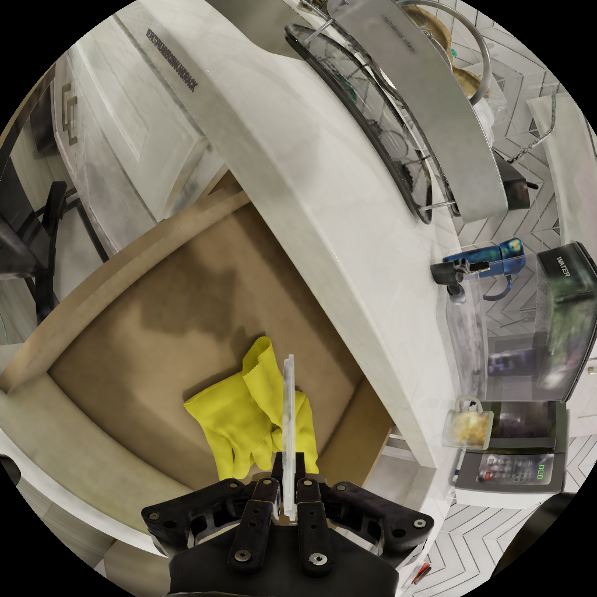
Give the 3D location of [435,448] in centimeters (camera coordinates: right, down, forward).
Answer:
(22.3, 24.4, 27.9)

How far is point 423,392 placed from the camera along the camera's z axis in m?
0.234

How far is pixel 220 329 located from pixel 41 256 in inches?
26.20

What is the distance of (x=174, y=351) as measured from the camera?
254 millimetres

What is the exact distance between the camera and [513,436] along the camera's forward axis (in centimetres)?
34.6

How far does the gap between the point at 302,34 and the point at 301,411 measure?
22.04 inches

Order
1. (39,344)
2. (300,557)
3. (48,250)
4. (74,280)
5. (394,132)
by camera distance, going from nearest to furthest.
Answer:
(300,557)
(39,344)
(394,132)
(48,250)
(74,280)

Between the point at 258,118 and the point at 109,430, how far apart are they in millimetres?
336

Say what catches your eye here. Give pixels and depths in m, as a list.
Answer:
- clear water container [530,343]: 0.204 m
- clear round lid [289,428]: 0.127 m
- mug [477,435]: 0.255 m
- dish rack [419,84]: 0.137 m

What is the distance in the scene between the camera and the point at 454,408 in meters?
0.372

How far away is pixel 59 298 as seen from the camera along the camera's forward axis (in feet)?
1.801

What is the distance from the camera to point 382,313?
0.177 m

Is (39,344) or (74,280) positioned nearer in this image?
(39,344)

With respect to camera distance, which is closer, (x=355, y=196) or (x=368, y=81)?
(x=355, y=196)

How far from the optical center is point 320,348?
425mm

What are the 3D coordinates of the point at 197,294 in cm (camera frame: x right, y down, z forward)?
(-13.1, -0.5, 28.5)

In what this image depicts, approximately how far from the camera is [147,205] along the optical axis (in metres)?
0.270

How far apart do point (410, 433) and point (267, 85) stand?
16.02 inches
